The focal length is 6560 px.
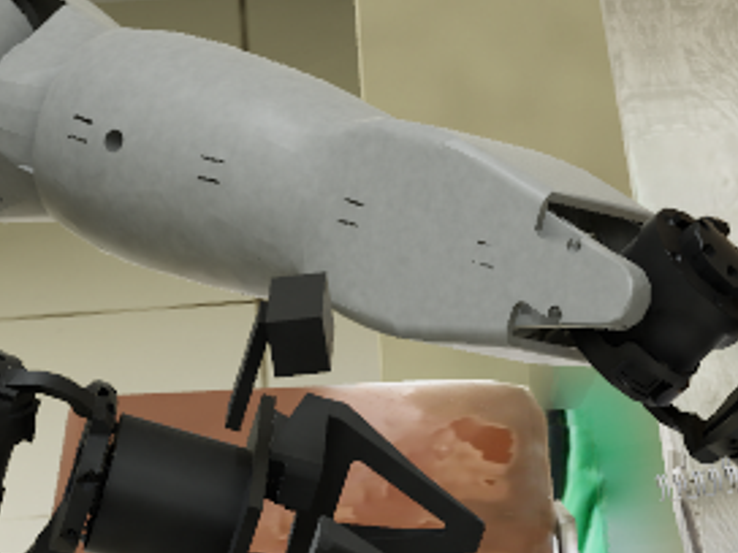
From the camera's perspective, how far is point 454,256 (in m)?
2.772

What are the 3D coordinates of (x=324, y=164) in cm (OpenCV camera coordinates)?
(-1.9, -4.8, 282.5)

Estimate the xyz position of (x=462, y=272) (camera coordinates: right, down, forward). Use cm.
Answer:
(4.0, -0.2, 276.9)

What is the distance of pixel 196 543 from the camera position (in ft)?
8.417

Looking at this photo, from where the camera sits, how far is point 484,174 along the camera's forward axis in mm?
2769

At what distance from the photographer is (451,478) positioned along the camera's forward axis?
353.4cm

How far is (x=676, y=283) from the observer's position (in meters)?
2.726

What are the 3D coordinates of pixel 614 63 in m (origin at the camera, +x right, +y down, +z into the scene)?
(0.137, -0.119, 3.657)

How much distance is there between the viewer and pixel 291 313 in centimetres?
253.9

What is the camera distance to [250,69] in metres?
2.878

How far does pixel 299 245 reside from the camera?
2.828 metres

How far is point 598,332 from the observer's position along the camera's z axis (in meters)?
2.741
